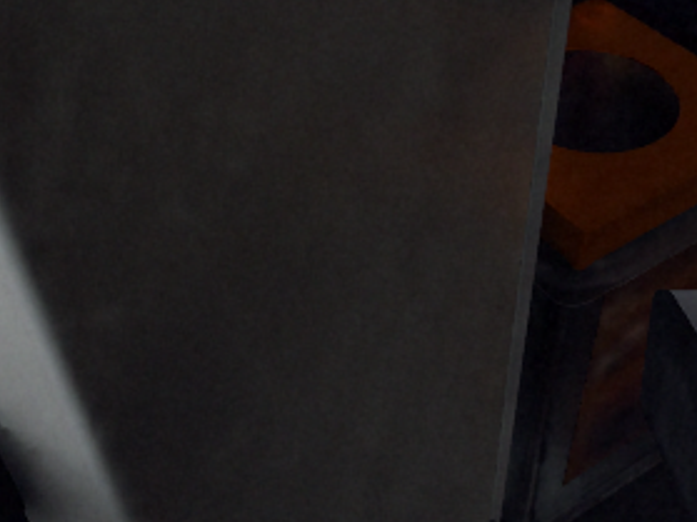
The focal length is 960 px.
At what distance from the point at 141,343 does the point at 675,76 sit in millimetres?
1121

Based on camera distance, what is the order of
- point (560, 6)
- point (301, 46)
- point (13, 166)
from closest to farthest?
1. point (13, 166)
2. point (301, 46)
3. point (560, 6)

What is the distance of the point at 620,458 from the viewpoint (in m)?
1.461

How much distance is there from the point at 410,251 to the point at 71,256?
200 millimetres

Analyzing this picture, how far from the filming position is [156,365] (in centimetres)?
12.1

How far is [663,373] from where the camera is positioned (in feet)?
0.432

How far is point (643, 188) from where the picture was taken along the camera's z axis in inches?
39.24

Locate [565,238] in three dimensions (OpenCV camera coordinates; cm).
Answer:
(22.4, -2.3, 98.6)

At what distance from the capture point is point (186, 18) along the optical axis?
11.1 cm

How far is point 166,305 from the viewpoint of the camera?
0.121 m

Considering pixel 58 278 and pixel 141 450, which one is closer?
pixel 58 278

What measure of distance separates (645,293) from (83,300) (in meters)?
1.100

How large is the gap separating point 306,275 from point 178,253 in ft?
0.201

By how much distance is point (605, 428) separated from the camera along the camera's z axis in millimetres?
1326

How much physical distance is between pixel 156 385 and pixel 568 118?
1.300 m

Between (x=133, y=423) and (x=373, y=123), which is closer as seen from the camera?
(x=133, y=423)

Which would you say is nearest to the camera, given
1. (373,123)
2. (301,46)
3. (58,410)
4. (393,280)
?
(58,410)

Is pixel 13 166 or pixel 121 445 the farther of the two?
pixel 121 445

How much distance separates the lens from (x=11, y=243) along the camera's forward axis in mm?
87

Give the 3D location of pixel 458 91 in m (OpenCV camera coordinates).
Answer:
(0.038, -0.058, 0.327)

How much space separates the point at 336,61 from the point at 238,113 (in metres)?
0.047

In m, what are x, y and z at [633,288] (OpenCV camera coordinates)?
(0.329, 0.032, 1.104)

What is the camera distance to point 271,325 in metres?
0.165
